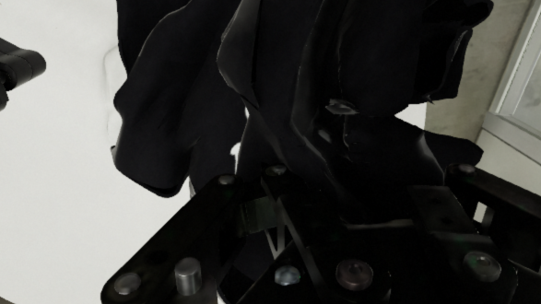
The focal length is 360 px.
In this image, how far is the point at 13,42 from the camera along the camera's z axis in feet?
1.596

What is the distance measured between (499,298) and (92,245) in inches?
27.59

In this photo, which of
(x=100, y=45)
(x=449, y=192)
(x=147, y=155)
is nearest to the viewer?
(x=449, y=192)

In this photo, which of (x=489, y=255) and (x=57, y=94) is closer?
(x=489, y=255)

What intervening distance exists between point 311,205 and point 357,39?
0.062 metres

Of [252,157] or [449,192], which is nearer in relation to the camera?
[449,192]

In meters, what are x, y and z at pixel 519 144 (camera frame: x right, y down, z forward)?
(0.834, -0.026, 1.212)

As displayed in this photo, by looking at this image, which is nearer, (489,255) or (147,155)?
(489,255)

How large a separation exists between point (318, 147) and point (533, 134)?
52.78 inches

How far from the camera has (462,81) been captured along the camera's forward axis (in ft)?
4.295

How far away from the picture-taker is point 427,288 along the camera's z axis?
0.255 feet

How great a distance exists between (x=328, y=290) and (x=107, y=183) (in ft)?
1.960

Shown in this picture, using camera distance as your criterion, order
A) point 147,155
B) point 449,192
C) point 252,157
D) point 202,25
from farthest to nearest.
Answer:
1. point 147,155
2. point 202,25
3. point 252,157
4. point 449,192

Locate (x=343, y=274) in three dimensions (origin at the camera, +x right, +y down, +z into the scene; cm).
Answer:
(1.4, 2.3, 6.8)

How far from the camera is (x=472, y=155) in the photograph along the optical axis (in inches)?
9.18

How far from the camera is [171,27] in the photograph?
16.2 centimetres

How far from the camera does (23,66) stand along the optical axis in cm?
30.8

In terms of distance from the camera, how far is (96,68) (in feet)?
1.673

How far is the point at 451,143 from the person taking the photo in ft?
0.783

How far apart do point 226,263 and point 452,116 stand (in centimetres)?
145.3

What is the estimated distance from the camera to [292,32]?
4.18 inches

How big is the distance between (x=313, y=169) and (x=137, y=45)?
4.66 inches

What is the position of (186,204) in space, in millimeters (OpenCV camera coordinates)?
(-25, 16, 104)
